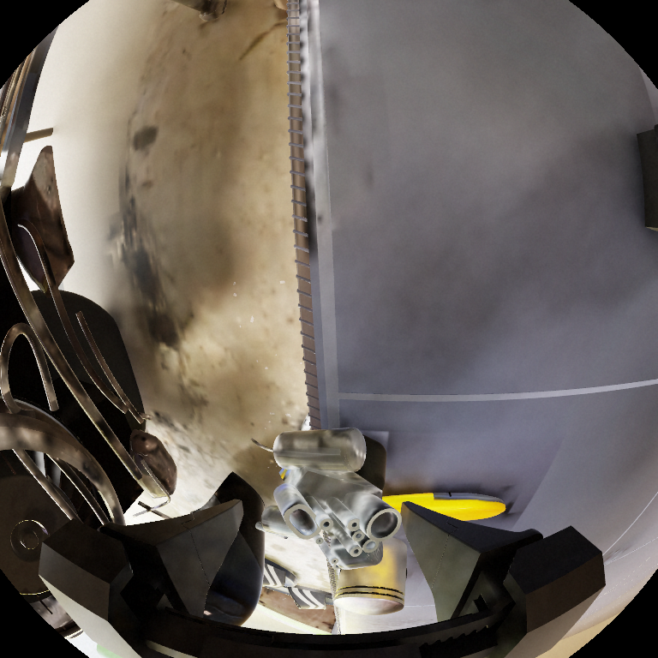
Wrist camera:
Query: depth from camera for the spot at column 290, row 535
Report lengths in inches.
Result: ~4.6 in
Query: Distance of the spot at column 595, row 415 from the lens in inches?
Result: ~4.8 in
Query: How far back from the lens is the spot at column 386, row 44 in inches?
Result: ~3.4 in
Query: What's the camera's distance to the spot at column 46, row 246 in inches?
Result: ~5.9 in
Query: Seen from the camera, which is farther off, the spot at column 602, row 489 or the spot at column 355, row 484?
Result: the spot at column 602, row 489
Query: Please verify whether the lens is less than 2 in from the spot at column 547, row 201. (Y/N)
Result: N
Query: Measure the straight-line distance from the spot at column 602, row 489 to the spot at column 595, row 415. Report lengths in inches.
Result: ~4.6 in
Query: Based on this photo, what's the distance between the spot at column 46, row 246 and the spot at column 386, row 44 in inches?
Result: ~11.6 in
